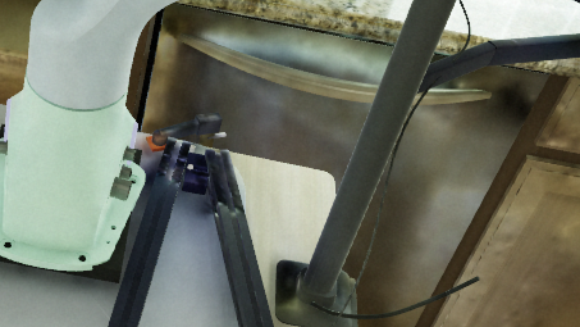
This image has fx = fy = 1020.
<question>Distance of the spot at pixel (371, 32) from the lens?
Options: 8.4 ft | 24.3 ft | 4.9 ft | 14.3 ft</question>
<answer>4.9 ft</answer>
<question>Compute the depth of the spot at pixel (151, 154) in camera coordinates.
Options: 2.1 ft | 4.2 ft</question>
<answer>4.2 ft</answer>
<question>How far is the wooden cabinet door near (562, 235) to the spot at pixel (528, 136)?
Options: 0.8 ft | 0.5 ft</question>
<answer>0.8 ft</answer>
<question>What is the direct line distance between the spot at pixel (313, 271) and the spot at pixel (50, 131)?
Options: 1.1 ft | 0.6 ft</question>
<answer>1.1 ft</answer>
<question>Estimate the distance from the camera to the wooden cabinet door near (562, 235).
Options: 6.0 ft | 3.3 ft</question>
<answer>6.0 ft</answer>
